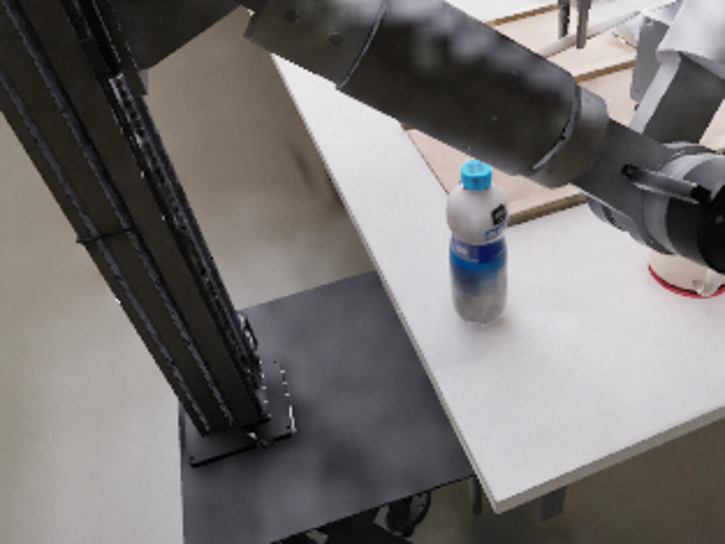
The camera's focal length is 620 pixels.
Is the breadth of the plastic drink bottle at (480,288) smaller than 10 centimetres? True or false? true
